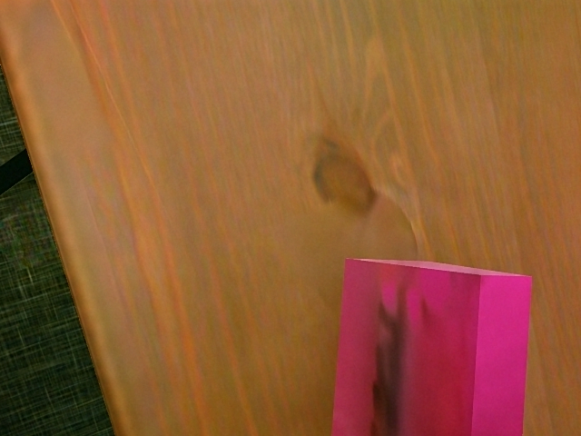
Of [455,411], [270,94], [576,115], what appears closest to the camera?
[455,411]

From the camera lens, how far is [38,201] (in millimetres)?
883

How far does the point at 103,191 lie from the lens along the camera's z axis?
0.204 m

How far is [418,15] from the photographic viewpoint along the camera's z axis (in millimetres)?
237

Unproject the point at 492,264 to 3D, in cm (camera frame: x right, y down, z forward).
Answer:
(8.7, 2.0, 25.6)

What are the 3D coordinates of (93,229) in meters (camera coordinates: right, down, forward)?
(-0.067, 0.004, 0.204)

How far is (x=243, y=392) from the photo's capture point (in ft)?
0.737

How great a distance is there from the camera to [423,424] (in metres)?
0.133

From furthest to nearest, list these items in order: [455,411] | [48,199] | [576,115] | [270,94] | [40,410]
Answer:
[40,410] > [576,115] > [270,94] > [48,199] > [455,411]

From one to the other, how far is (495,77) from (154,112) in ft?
0.464

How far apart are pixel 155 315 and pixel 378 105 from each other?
116 mm

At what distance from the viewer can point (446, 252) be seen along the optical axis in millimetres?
248

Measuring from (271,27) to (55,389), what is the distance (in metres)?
0.843

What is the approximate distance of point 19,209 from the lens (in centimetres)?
87.6

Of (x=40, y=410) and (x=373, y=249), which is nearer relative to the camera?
(x=373, y=249)

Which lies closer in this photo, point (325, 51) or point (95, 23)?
point (95, 23)

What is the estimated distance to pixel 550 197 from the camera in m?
0.263

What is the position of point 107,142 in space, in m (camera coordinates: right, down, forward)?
(-0.062, -0.026, 0.203)

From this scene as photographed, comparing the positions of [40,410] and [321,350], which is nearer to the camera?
[321,350]

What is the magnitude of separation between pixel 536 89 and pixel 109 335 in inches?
7.92

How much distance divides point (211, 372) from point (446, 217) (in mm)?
113

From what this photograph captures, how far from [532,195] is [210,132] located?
144 mm

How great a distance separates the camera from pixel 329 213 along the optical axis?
0.231m
